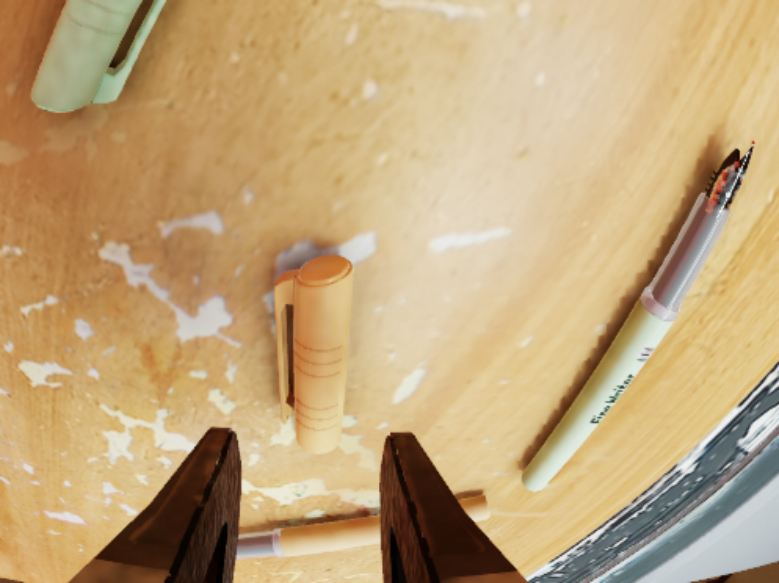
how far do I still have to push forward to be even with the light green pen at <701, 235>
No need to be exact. I'd say 2 centimeters.
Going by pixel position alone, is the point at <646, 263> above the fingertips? Yes.
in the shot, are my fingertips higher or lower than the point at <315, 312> The fingertips are lower in the shot.
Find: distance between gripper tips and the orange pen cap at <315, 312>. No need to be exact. Approximately 3 centimeters.
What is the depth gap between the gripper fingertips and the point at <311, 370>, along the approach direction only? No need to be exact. Approximately 2 centimeters.
